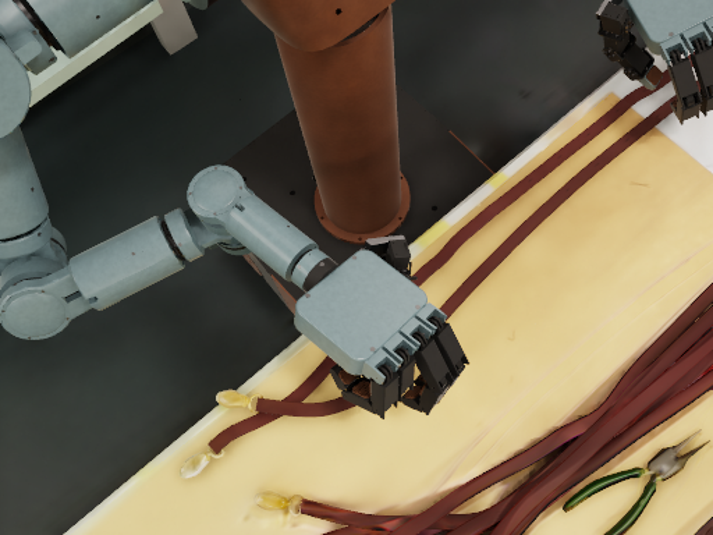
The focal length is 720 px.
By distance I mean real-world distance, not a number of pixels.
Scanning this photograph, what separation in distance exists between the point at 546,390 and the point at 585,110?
0.380 meters

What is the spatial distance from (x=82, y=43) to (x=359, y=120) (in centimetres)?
46.7

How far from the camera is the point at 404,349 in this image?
672 millimetres

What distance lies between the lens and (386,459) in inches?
32.22

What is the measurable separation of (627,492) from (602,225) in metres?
0.317

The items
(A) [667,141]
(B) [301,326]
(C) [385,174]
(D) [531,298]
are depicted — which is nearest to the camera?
(B) [301,326]

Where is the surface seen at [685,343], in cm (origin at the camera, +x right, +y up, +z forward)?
(37.5, -8.6, 82.5)

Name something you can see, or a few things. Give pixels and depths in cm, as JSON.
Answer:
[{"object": "long maroon strap", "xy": [628, 137], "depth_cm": 93.2}, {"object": "green handled pliers", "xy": [666, 466], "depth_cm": 78.3}]

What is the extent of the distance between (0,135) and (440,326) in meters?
0.424

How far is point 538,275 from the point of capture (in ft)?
2.890

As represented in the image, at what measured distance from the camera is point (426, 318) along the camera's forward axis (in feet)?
2.278

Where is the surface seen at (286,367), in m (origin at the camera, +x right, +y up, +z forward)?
(-0.084, -0.119, 0.866)

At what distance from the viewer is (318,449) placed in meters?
0.828

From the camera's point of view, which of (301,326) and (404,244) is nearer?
(301,326)

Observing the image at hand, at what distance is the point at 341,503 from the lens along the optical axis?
805 mm

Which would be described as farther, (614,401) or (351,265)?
(614,401)

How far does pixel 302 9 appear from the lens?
743mm

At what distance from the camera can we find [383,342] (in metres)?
0.668
